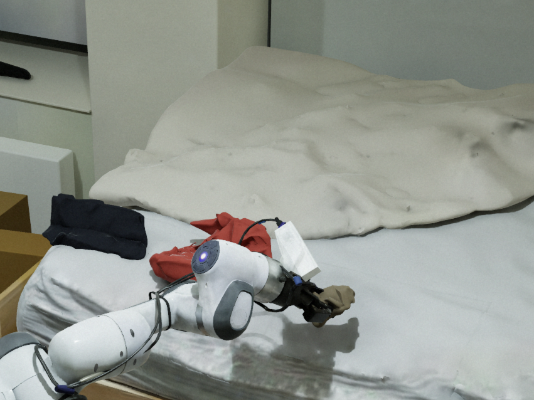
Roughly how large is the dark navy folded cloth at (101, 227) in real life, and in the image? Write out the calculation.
Actual span ≈ 23.8 cm
Endpoints: (50, 218), (146, 235)
Span in pixels = √((146 − 50)² + (235 − 218)²) = 97 px
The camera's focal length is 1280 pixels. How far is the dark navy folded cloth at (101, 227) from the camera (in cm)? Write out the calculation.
Distance from the camera = focal length × actual span / span in pixels = 1280 × 23.8 / 97 = 314.1 cm
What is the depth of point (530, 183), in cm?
312.3
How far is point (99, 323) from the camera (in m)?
2.188
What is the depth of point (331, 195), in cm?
298.2
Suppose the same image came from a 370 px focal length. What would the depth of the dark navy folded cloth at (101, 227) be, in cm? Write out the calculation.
Distance from the camera = focal length × actual span / span in pixels = 370 × 23.8 / 97 = 90.8 cm
